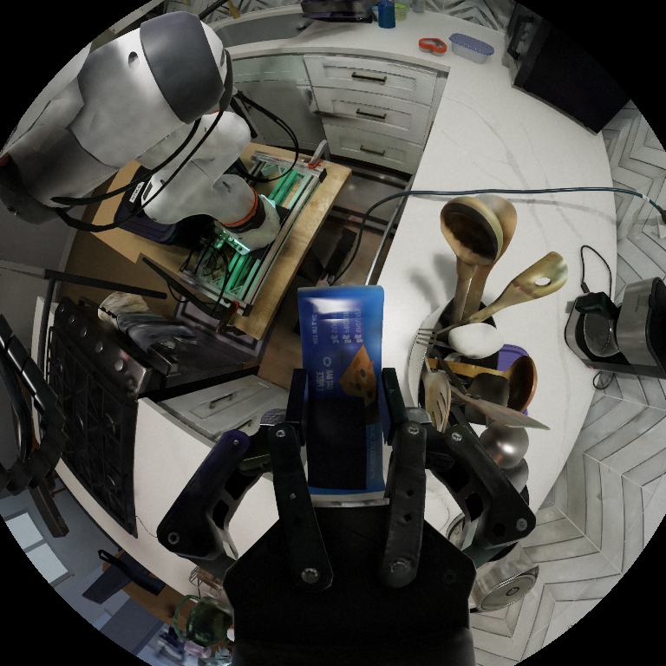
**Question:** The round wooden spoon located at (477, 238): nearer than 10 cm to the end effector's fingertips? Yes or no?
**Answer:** no

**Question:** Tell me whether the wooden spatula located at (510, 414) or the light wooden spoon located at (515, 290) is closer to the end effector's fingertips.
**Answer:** the wooden spatula

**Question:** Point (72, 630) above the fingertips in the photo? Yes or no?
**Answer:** no

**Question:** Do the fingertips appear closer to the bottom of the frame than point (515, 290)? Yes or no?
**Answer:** yes

